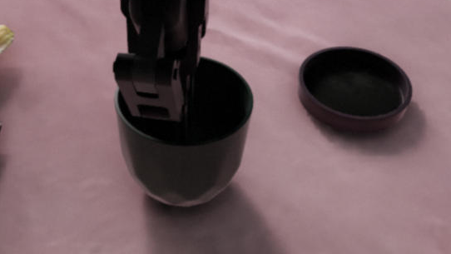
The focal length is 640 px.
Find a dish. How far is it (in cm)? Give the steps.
Position in the image: (327, 79)
Edge pixels: (297, 76), (408, 103)
Size in pixels = √((408 − 297)² + (103 − 76)²) = 114 px
Actual size ≈ 8.1 cm
Depth = focal length × actual size / size in pixels = 640 × 8.1 / 114 = 45.5 cm
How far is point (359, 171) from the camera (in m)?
0.423
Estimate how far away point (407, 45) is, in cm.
52.8
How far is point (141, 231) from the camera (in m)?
0.377
